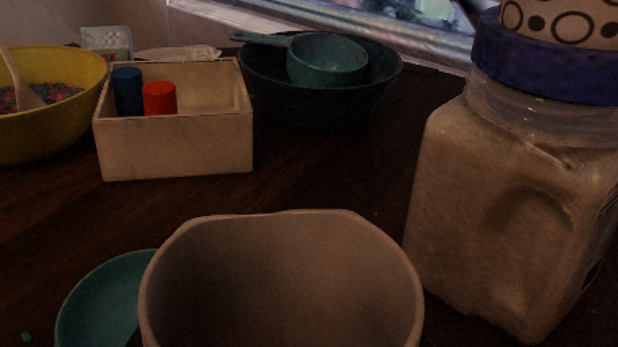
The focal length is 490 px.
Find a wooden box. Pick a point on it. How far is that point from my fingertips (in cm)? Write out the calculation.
Where the fingertips would meet: pixel (278, 337), depth ≈ 17.4 cm
Wooden box: pixel (135, 150), depth ≈ 41.8 cm
Ahead = object depth - fingertip depth = 41.8 - 17.4 = 24.4 cm
Right of the fingertips ≈ -11.8 cm
Down from the fingertips ≈ -5.8 cm
Distance = sqrt(ahead^2 + right^2 + down^2) = sqrt(24.4^2 + (-11.8)^2 + (-5.8)^2) = 27.7 cm
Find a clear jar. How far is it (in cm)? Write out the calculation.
Position in the image: (551, 218)
Edge pixels: (414, 177), (610, 239)
Apparent size = sqrt((610 - 414)^2 + (239 - 177)^2) = 206 px
Real size ≈ 11.8 cm
Depth = focal length * real size / apparent size = 490 * 11.8 / 206 = 28.1 cm
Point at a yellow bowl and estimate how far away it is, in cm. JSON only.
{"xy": [60, 119], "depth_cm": 42.8}
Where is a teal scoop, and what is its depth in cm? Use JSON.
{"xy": [322, 66], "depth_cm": 60.3}
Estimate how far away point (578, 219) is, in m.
0.242
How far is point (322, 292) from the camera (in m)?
0.186
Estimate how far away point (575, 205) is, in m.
0.239
